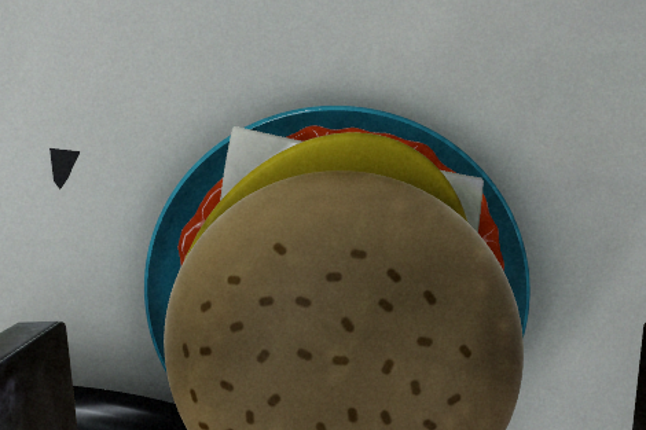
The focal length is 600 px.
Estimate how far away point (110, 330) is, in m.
0.167
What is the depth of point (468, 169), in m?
0.149
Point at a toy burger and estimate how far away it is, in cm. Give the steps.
Location: (373, 412)
Endpoints: (170, 296), (523, 356)
Apparent span = √((523 - 170)² + (356 - 296)²) = 358 px
Physical span ≈ 6.2 cm
Distance = focal length × physical span / apparent span = 600 × 6.2 / 358 = 10.4 cm
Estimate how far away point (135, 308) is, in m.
0.166
